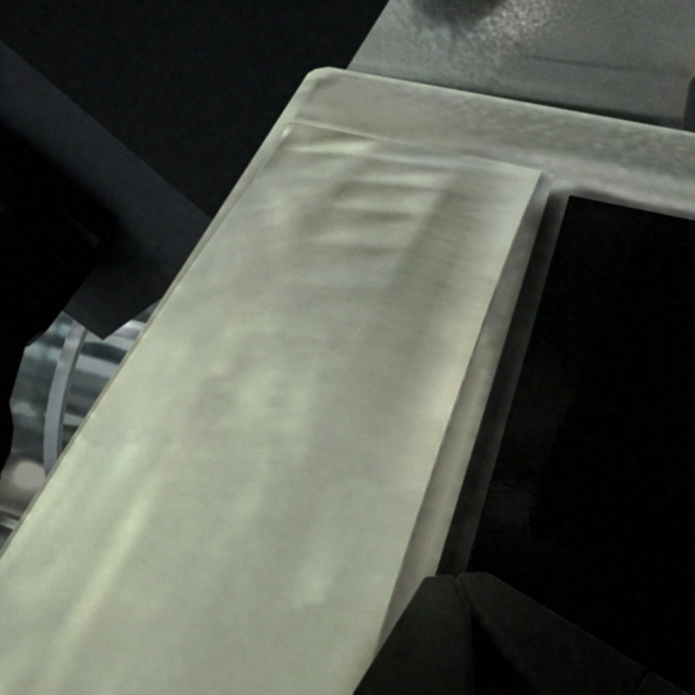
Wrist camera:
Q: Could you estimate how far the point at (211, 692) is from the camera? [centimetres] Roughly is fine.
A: 8 centimetres.
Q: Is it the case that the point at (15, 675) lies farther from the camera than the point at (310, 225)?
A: No.
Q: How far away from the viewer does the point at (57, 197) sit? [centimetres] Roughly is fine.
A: 31 centimetres.
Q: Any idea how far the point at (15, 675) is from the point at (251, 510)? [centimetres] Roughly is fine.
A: 3 centimetres.
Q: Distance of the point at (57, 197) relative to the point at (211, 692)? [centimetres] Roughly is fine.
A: 27 centimetres.
